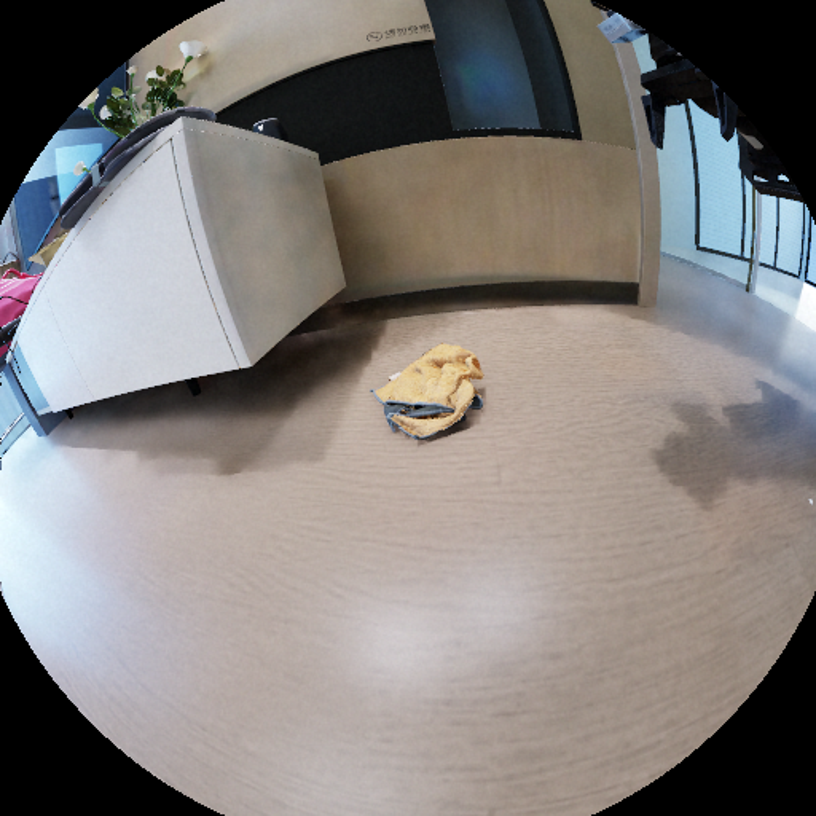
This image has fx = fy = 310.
Edge to edge, the orange cloth spans 132 millimetres.
The orange cloth sits 331 millimetres from the camera.
